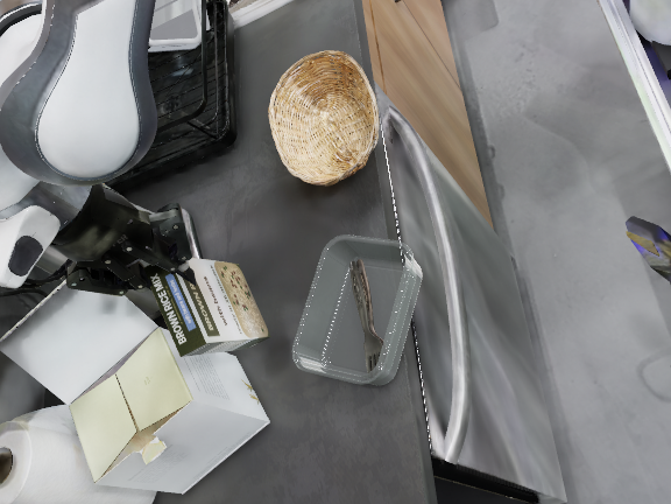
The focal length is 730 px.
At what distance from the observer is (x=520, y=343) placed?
4.847 ft

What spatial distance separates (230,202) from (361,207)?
9.20 inches

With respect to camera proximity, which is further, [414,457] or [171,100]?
[171,100]

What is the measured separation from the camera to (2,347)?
88.0 cm

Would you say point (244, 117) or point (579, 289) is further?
point (579, 289)

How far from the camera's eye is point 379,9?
1.384 metres

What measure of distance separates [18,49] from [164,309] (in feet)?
1.083

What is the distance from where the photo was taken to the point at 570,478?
5.076 feet

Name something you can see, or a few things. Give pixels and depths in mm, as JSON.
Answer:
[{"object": "dark fork", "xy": [358, 293], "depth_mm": 929}, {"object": "brown wicker basket", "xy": [319, 106], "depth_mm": 1099}, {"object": "black dish rack", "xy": [205, 61], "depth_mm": 1082}, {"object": "dishwasher door", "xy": [484, 345], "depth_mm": 1208}, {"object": "clear dish", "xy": [329, 316], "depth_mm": 938}, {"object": "white open cardboard box", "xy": [75, 334], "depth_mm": 880}]

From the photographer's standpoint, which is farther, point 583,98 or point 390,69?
point 583,98

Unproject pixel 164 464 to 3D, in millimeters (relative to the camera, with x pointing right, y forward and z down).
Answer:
(-205, 892, 256)

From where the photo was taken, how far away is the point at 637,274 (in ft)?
5.350

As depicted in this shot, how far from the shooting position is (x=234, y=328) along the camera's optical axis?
32.10 inches

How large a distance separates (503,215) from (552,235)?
0.143 metres

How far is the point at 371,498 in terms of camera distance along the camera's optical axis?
839 millimetres

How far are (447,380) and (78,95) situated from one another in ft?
2.191

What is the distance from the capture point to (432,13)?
74.22 inches

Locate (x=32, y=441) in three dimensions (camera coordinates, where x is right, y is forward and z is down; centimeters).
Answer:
(-34.4, 85.0, 21.5)
